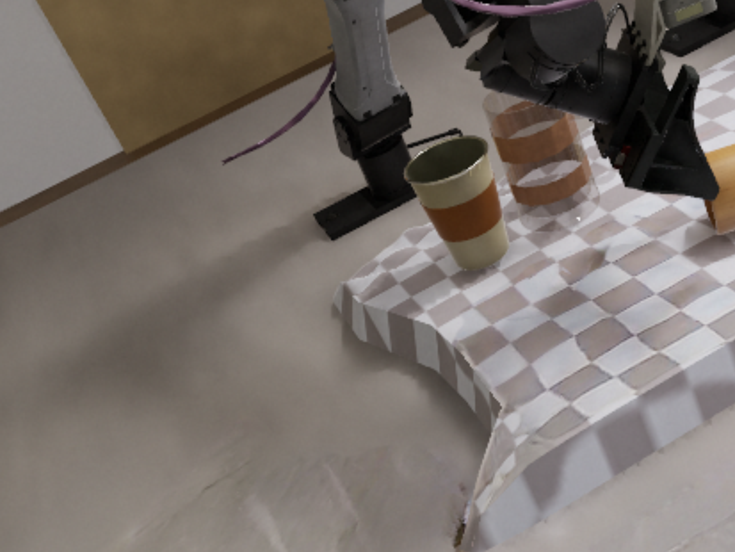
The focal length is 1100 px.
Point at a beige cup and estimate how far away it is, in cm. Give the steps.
Location: (447, 166)
Edge pixels: (441, 141), (470, 270)
Size in the image = sqrt((470 - 441)^2 + (270 - 141)^2) = 132 px
Actual size: about 12.6 cm
Distance = focal length * actual size / size in the image = 1100 * 12.6 / 132 = 105.0 cm
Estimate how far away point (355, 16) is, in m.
1.095
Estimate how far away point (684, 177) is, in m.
0.883
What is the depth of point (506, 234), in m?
1.062
